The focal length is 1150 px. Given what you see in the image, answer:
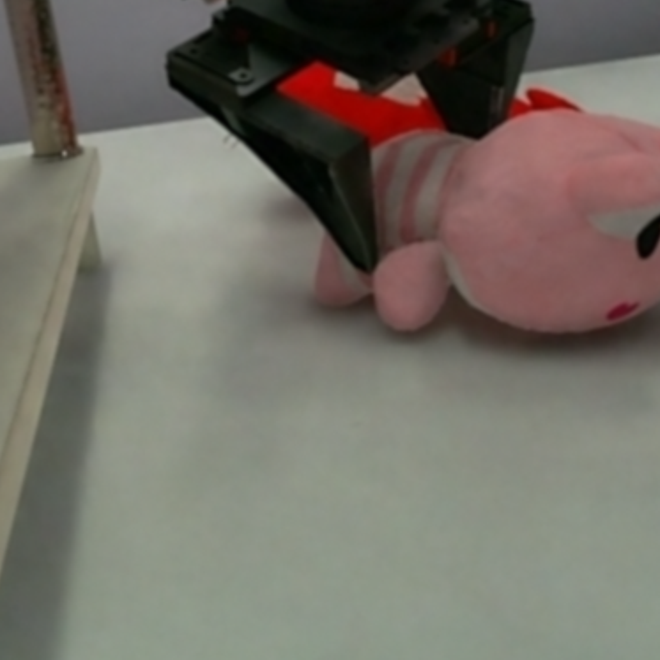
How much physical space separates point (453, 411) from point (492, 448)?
0.033m

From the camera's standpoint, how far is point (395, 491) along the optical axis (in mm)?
367

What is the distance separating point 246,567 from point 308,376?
0.439 feet

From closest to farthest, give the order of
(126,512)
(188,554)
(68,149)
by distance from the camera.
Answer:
(188,554), (126,512), (68,149)

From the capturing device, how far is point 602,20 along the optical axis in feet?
3.701

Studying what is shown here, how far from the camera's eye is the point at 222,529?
0.361 m

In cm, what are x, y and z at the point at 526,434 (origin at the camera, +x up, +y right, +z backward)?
(-3.4, 6.6, -39.0)

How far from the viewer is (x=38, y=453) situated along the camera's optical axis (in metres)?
0.431

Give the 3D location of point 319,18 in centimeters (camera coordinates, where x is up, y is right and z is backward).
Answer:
(12.7, -0.4, -46.0)

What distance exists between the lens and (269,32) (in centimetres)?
47.2

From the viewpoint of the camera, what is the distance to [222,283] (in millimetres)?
591

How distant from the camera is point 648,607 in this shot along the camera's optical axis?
11.61 inches

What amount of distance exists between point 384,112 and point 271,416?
276 millimetres

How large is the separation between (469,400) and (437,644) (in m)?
0.139

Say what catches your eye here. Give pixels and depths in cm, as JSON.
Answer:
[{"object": "pink stuffed toy", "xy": [552, 181], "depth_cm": 41.6}]

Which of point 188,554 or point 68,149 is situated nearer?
point 188,554

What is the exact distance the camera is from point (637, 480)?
35.2 cm
